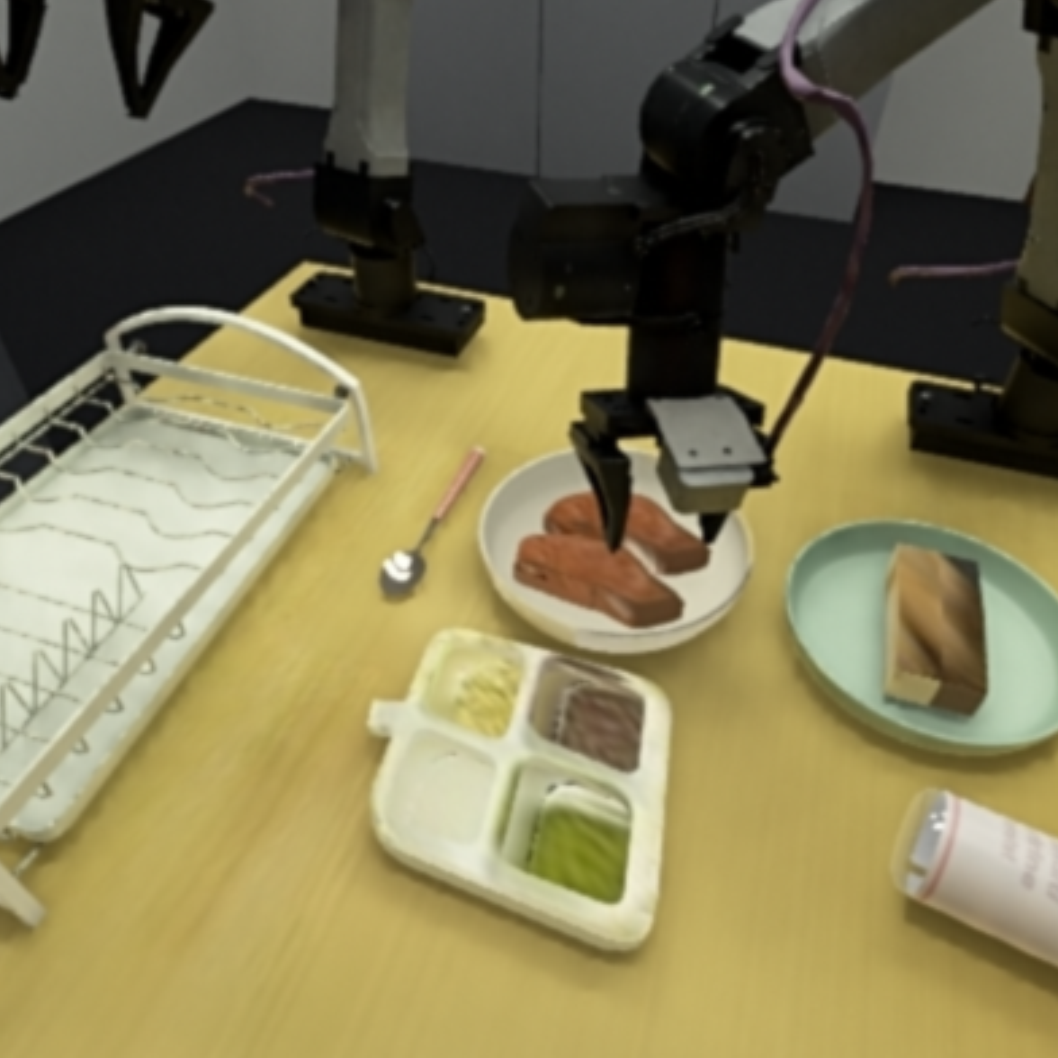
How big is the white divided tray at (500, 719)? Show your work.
Actual span ≈ 16.8 cm
Edge pixels: (385, 747), (663, 824)
Span in the image = √((663 - 385)² + (824 - 747)²) = 288 px
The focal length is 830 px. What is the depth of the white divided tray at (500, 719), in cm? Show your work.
Depth = focal length · actual span / span in the image = 830 · 16.8 / 288 = 48.4 cm
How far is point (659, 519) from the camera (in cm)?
65.3
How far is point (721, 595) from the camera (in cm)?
61.8
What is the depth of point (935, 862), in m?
0.430
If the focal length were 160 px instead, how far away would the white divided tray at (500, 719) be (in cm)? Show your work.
Depth = focal length · actual span / span in the image = 160 · 16.8 / 288 = 9.3 cm
